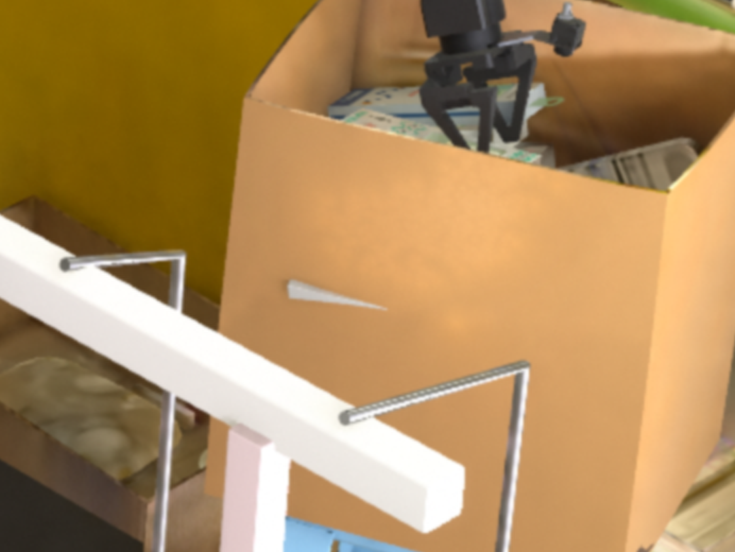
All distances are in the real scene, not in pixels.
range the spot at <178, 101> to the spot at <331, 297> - 3.3 feet
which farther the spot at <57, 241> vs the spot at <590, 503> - the spot at <57, 241>
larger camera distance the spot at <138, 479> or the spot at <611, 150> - the spot at <138, 479>
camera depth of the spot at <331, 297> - 13.7 feet
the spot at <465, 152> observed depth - 13.3 feet
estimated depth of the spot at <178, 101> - 16.9 feet
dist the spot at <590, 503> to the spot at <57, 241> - 4.3 feet
